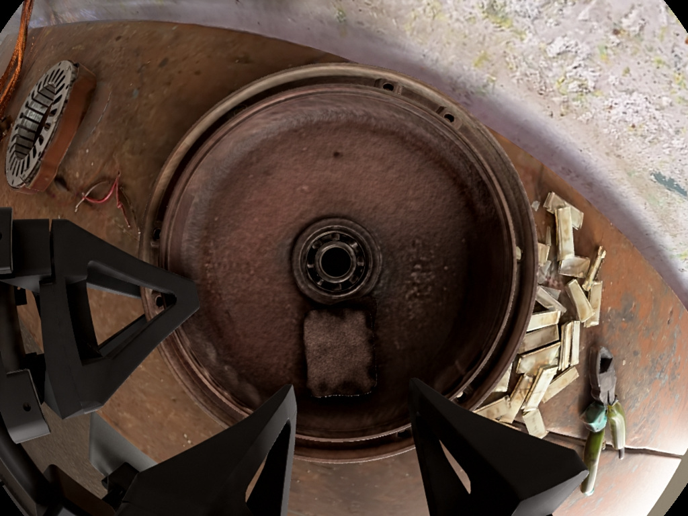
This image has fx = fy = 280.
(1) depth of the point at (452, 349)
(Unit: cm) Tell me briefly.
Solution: 13.3 cm.
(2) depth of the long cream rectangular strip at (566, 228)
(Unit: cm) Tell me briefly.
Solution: 15.2 cm.
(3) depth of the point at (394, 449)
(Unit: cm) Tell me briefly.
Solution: 11.8 cm.
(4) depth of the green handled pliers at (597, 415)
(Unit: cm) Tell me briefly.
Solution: 14.0 cm.
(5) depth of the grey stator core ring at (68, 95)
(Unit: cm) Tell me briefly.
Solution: 13.4 cm.
